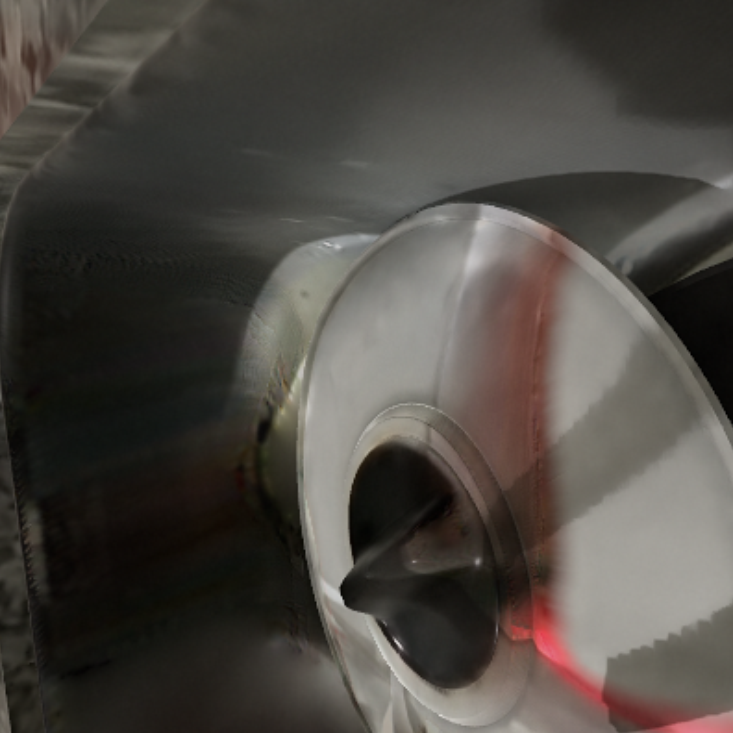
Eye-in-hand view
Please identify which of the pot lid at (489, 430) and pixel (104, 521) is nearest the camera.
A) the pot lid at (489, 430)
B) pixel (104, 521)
A) the pot lid at (489, 430)
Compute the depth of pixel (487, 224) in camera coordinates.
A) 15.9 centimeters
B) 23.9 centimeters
A) 15.9 centimeters
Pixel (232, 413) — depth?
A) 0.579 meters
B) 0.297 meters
B) 0.297 meters
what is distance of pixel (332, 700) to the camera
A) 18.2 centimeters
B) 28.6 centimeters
B) 28.6 centimeters
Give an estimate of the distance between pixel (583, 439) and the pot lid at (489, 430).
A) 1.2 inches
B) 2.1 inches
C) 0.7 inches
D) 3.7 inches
A) 1.2 inches
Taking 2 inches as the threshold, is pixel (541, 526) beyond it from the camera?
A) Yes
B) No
A) Yes
